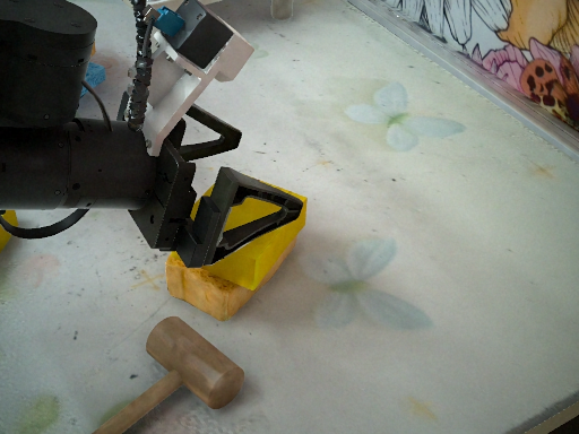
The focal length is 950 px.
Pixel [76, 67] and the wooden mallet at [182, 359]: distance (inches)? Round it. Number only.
8
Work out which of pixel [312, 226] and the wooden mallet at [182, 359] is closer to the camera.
wooden mallet at [182, 359]
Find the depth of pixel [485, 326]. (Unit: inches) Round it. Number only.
28
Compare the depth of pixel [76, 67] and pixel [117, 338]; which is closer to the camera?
pixel [76, 67]
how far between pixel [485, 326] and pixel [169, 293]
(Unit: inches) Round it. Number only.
9
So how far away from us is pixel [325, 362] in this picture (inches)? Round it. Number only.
26
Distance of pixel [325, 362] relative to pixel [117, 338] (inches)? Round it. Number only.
6
